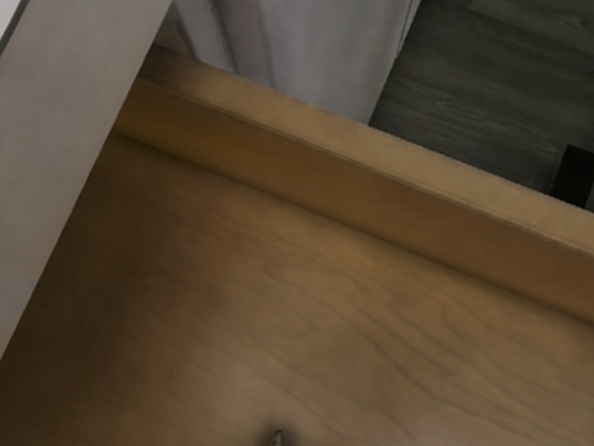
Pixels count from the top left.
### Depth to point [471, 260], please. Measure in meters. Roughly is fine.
About 0.20 meters.

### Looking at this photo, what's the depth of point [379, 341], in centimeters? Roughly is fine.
About 22 centimeters.

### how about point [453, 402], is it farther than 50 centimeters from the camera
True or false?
False.

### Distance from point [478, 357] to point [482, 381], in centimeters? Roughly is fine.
About 1 centimeter.

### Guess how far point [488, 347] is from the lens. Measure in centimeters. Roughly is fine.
About 21 centimeters.

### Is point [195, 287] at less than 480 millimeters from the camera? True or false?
True.

